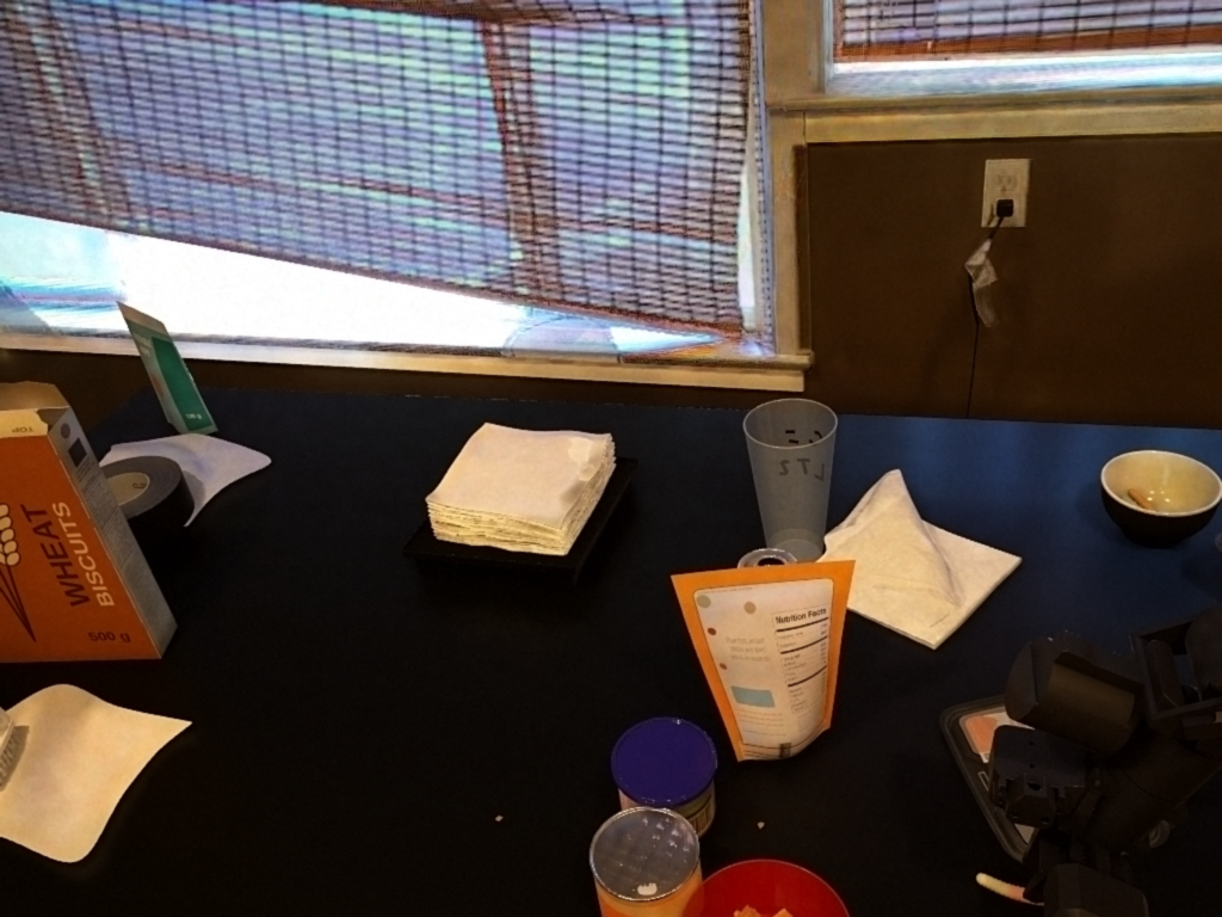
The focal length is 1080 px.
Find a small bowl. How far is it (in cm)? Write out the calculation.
Position in the image: (1155, 477)
Edges: (1161, 451), (1161, 548)
Apparent span = 548 − 451 = 97 px
Actual span ≈ 10.7 cm
Distance = focal length × actual span ÷ apparent span = 1080 × 10.7 ÷ 97 = 119.1 cm
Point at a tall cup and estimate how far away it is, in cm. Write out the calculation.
Position in the image: (775, 435)
Edges: (753, 475), (830, 484)
Apparent span = √((830 − 753)² + (484 − 475)²) = 78 px
Actual span ≈ 7.8 cm
Distance = focal length × actual span ÷ apparent span = 1080 × 7.8 ÷ 78 = 108.0 cm
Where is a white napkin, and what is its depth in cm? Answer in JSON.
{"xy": [62, 773], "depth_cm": 104.5}
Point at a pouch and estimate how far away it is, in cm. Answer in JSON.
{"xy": [781, 628], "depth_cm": 89.2}
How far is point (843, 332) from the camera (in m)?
2.006
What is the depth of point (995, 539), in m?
1.161
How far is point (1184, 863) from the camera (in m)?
0.821
